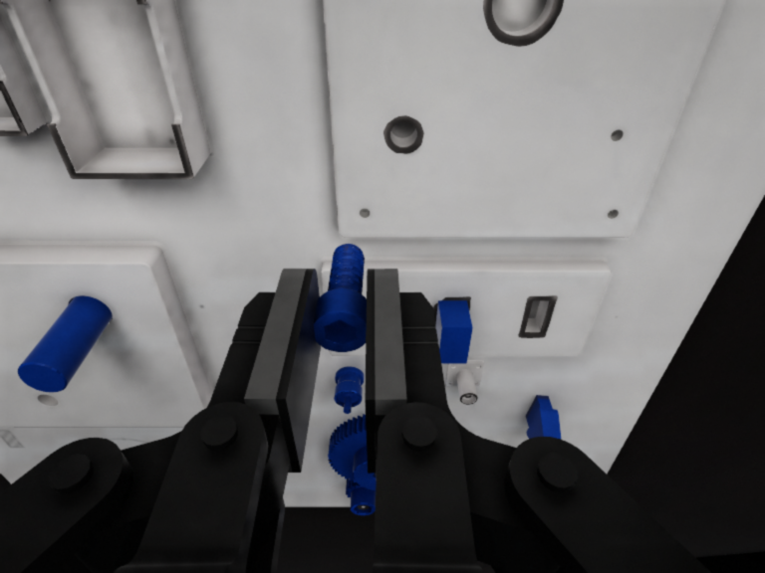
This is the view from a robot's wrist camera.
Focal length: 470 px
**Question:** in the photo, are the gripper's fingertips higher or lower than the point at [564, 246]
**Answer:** lower

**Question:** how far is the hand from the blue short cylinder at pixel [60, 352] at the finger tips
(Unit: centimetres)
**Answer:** 12.5

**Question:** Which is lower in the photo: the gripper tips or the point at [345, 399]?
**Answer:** the point at [345, 399]

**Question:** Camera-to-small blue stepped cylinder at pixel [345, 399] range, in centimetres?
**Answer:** 22.7

